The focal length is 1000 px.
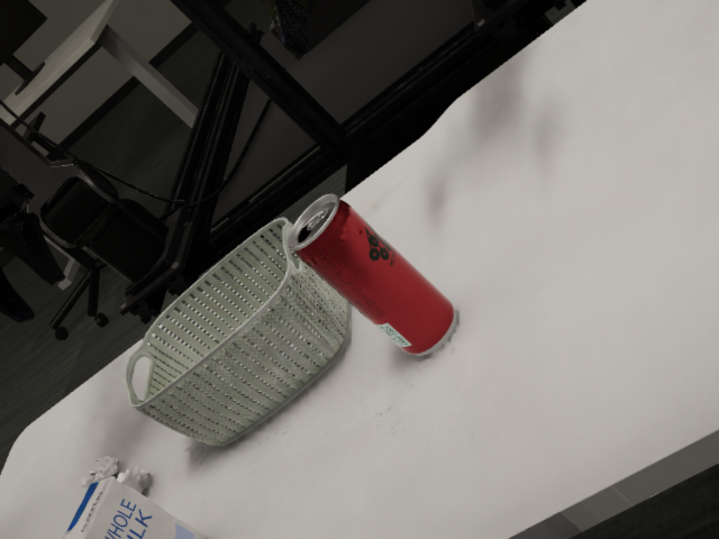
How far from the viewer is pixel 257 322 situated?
868 millimetres

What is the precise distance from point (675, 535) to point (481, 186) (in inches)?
31.04

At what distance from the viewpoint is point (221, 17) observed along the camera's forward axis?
119.7cm

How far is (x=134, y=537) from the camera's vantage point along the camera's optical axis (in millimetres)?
819

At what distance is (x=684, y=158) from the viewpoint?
746 mm

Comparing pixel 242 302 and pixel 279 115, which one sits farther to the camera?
pixel 279 115

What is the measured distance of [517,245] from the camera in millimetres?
830

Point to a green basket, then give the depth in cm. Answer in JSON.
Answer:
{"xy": [212, 395], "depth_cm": 90.3}

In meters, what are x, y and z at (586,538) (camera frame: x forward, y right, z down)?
(1.581, 0.359, 0.424)

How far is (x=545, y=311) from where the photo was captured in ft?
2.444

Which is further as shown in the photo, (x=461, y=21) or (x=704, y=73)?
(x=461, y=21)

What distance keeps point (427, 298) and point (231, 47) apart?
0.556 metres

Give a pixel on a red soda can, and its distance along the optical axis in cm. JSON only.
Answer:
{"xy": [358, 245], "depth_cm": 76.2}

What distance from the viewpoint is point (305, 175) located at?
52.67 inches

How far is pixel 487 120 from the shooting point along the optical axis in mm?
1020

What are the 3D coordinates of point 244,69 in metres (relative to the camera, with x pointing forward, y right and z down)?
(1.232, -0.141, -0.246)

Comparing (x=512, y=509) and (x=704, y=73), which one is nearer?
(x=512, y=509)

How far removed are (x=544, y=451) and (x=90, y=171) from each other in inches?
33.18

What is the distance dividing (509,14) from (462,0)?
227mm
